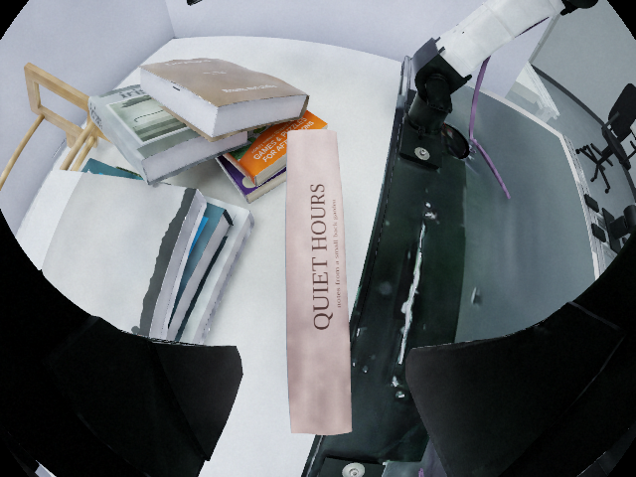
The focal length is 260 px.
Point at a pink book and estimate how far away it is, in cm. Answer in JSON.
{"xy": [320, 181], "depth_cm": 17.9}
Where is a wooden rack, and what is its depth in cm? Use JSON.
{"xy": [92, 132], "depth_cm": 31.8}
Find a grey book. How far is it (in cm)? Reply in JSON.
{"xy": [130, 115], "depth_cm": 22.3}
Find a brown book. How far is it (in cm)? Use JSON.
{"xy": [242, 91], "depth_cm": 24.2}
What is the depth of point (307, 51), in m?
0.504
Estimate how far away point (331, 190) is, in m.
0.177
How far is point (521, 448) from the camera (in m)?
0.027
